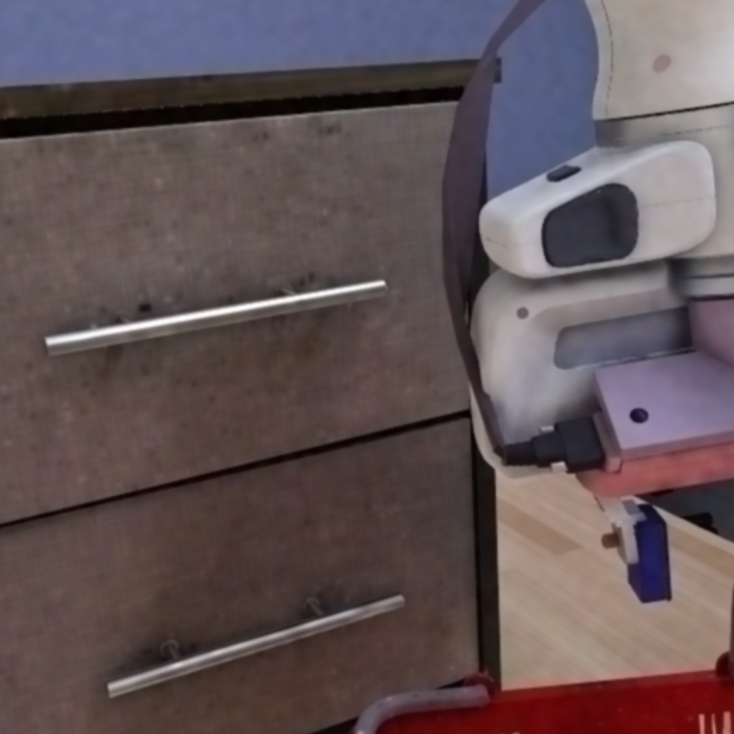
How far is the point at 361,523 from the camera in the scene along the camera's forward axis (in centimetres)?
63.3

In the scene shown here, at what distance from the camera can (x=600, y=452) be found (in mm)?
319

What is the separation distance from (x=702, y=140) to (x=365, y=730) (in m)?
0.324

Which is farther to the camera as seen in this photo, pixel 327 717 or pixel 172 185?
pixel 327 717

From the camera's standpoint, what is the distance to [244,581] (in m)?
0.604

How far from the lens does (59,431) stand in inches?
20.64

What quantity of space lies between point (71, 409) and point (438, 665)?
33.2cm

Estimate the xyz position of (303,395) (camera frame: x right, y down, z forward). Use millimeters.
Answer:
(-39, 17, 590)

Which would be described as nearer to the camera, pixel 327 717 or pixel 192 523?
pixel 192 523

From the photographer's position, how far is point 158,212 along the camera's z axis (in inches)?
20.54

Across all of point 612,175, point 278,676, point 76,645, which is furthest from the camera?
point 278,676

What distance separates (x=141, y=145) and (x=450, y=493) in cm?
30.6

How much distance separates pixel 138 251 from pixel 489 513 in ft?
1.005

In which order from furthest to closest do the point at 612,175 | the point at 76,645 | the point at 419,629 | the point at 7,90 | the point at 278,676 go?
the point at 419,629, the point at 278,676, the point at 76,645, the point at 7,90, the point at 612,175

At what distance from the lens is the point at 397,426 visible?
62.8cm

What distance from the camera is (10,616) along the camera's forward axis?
54.2 cm

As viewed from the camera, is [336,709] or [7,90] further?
[336,709]

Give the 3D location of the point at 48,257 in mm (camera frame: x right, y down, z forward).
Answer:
(-164, -56, 501)

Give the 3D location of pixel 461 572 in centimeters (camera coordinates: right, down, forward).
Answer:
(6.7, 14.7, 68.0)

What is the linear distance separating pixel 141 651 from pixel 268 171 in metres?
0.298

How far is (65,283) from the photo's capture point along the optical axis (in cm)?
50.8

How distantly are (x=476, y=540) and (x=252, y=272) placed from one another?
25.9 centimetres

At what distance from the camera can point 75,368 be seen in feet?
1.707
